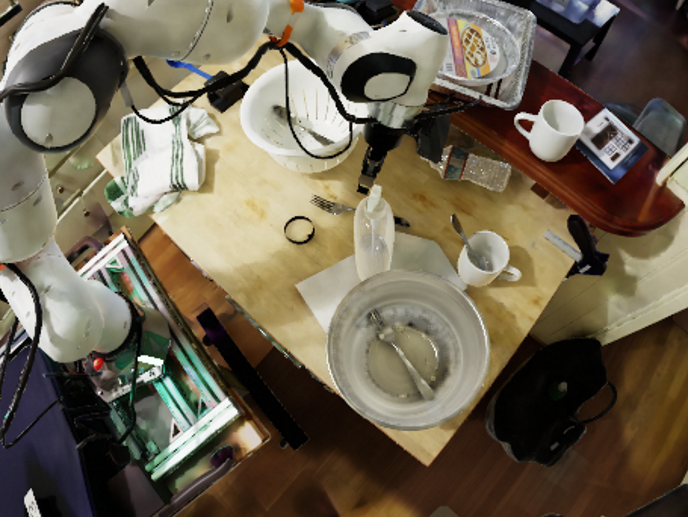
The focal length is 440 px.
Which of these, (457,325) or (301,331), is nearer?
(457,325)

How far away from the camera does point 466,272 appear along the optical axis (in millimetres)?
780

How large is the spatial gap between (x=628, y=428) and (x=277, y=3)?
1946 mm

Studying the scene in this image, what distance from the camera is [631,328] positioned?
3.664 feet

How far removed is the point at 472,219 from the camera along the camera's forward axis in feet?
2.911

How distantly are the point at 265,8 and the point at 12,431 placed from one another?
0.869 metres

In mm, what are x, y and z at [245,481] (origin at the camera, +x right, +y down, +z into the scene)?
(-396, 852, 1531)

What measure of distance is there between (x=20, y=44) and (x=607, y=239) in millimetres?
1191

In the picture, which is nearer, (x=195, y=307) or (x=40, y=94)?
(x=40, y=94)

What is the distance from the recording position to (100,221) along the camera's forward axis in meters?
1.632

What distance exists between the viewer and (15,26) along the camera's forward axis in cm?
121.6

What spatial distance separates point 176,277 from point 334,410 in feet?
2.950

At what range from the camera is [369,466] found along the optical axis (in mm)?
1536

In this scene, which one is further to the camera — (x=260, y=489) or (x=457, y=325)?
(x=260, y=489)

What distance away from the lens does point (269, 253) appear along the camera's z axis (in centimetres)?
87.8

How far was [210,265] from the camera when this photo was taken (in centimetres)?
87.5

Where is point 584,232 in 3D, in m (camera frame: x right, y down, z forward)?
(0.458, -0.055, 0.757)
